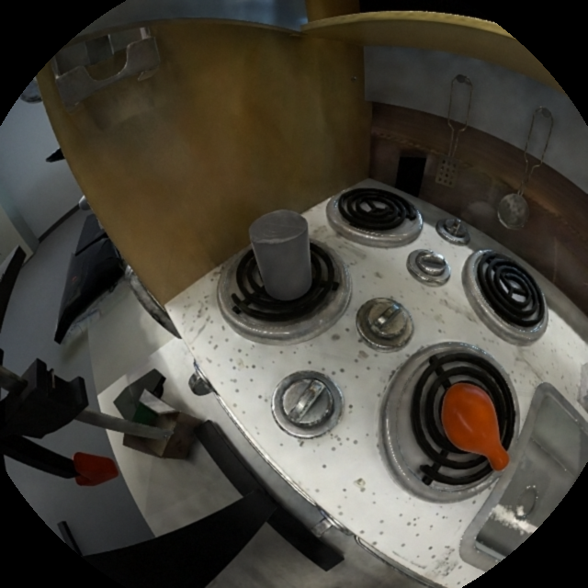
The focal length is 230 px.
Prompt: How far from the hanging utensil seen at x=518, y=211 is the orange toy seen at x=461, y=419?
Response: ~23.9 centimeters

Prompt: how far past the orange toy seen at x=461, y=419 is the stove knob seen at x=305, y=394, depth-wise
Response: ~4.6 centimeters

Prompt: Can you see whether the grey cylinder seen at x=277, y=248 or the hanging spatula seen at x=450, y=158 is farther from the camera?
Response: the hanging spatula

